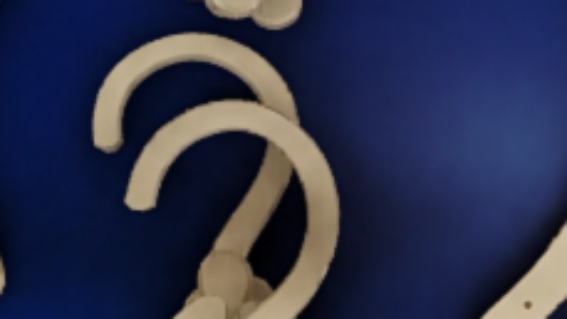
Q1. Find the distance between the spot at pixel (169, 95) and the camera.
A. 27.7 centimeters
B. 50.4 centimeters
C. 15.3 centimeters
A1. A

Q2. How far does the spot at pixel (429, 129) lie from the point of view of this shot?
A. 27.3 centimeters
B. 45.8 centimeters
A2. A

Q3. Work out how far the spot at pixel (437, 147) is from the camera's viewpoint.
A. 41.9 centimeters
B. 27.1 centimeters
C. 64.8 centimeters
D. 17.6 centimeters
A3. B

